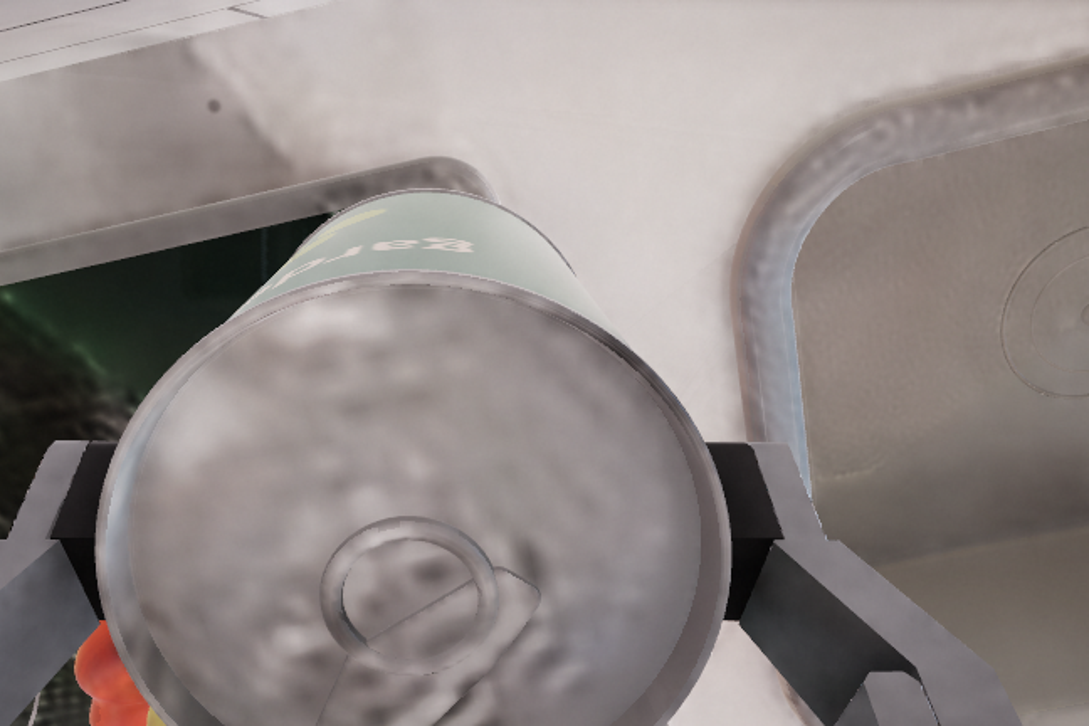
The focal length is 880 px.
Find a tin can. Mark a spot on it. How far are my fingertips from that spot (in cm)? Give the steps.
Where the fingertips would meet: at (420, 464), depth ≈ 12.2 cm
Tin can: at (375, 553), depth ≈ 9.7 cm
Ahead = object depth - fingertip depth = 9.7 - 12.2 = -2.5 cm
Right of the fingertips ≈ -0.4 cm
Down from the fingertips ≈ 0.7 cm
Distance = sqrt(ahead^2 + right^2 + down^2) = sqrt((-2.5)^2 + (-0.4)^2 + 0.7^2) = 2.6 cm
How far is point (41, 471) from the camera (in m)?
0.109
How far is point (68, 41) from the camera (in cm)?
15.0
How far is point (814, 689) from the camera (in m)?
0.104
